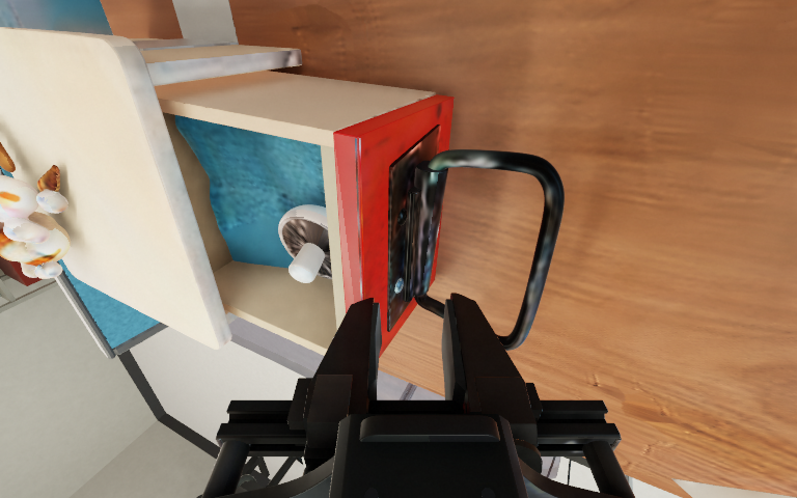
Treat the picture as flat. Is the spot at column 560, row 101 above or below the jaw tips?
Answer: The spot at column 560, row 101 appears above the jaw tips in the picture.
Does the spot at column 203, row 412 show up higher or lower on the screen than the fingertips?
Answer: In the image, the spot at column 203, row 412 appears lower than the fingertips.
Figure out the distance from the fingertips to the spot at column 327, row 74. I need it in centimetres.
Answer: I estimate 14.8 cm.
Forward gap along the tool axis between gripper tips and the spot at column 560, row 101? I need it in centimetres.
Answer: About 7.2 cm along the axis.
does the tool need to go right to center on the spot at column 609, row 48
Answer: yes
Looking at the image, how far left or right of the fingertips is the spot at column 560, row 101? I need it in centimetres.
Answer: 6.6 cm to the right to line up with the spot at column 560, row 101.
